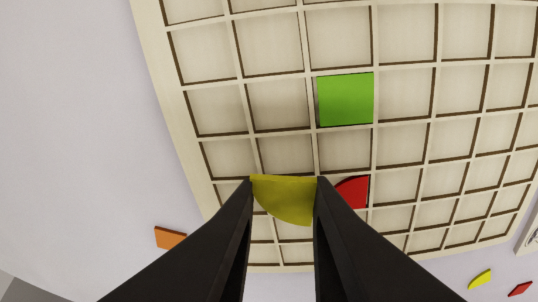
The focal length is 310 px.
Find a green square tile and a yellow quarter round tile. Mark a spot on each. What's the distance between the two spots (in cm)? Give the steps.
Green square tile: at (356, 93), depth: about 13.0 cm
Yellow quarter round tile: at (290, 198), depth: about 11.0 cm
Difference in the image plane: about 4.9 cm
Depth difference = 13.0 - 11.0 = 2.0 cm
Distance = sqrt(difference in the image plane^2 + depth difference^2) = sqrt(4.9^2 + 2.0^2) = 5.3 cm
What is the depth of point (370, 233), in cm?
6.7
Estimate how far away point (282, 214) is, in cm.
11.5
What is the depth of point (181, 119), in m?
0.144
